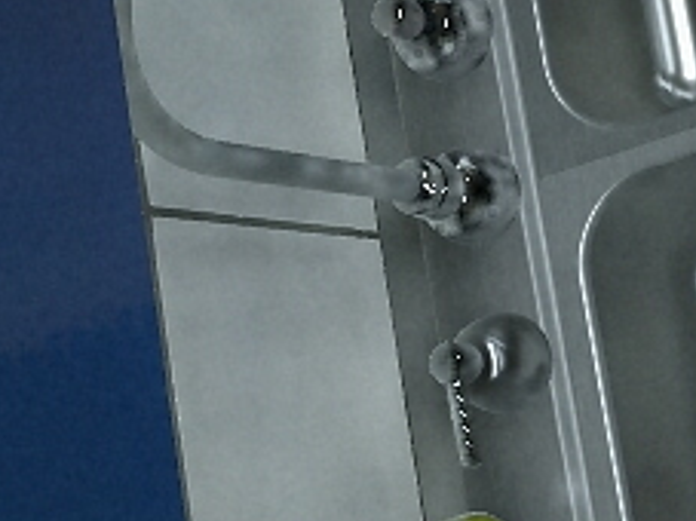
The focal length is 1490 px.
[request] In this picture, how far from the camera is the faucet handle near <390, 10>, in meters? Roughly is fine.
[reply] The z-distance from the camera to the faucet handle near <390, 10> is 0.86 m.
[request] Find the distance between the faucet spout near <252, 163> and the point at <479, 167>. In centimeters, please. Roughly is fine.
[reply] The Euclidean distance from the faucet spout near <252, 163> to the point at <479, 167> measures 18 cm.
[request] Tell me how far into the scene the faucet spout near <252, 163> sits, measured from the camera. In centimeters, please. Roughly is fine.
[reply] The faucet spout near <252, 163> is at a depth of 73 cm.
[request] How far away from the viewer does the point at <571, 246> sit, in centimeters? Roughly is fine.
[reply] From the lens, the point at <571, 246> is about 86 cm away.
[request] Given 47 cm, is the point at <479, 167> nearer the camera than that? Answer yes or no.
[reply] No
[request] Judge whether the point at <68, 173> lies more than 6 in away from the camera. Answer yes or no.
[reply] Yes
